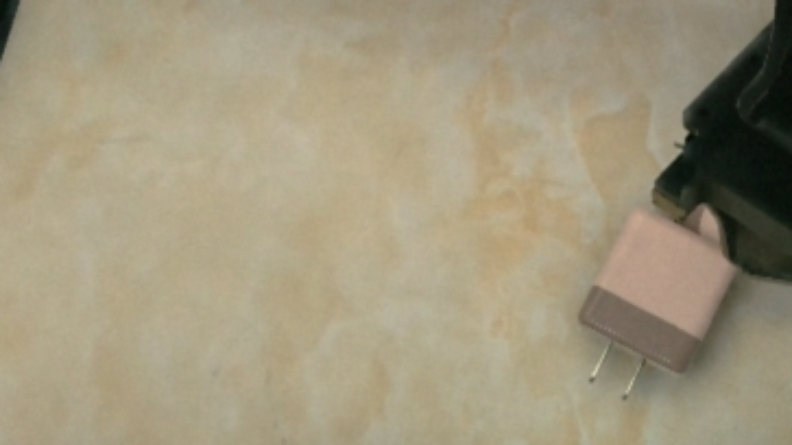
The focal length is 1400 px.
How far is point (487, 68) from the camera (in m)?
0.532
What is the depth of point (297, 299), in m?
0.520
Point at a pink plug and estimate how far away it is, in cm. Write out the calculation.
Position in the image: (651, 273)
Edge pixels: (593, 283), (702, 337)
Size in the image = √((702 − 593)² + (337 − 283)²) = 122 px
Actual size ≈ 4.1 cm
Distance from the camera = focal length × actual size / size in the image = 1400 × 4.1 / 122 = 47.0 cm
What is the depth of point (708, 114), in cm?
33.6
